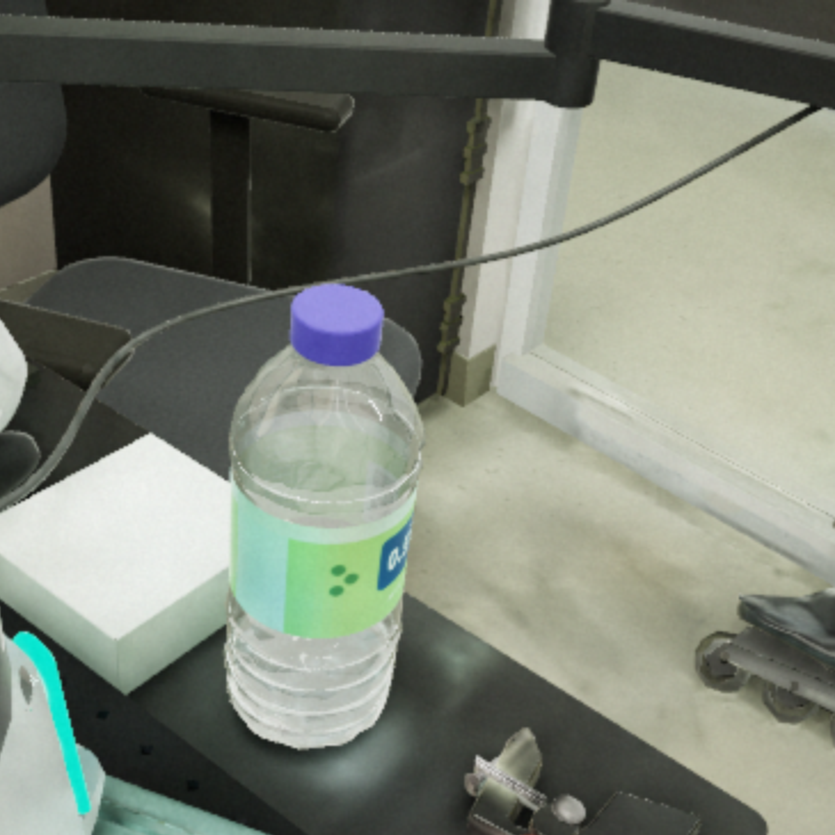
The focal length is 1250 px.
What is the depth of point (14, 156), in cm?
136.4
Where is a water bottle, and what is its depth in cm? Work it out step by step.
Pixel: (319, 618)
Endpoints: (231, 513), (411, 518)
Apparent size = √((411 - 231)² + (518 - 513)²) = 180 px
Real size ≈ 6.3 cm
Distance from the camera = focal length × real size / apparent size = 1250 × 6.3 / 180 = 43.8 cm
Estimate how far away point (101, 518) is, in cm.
55.2
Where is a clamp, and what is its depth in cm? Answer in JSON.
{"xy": [648, 833], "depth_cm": 46.8}
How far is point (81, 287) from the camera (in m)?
1.45
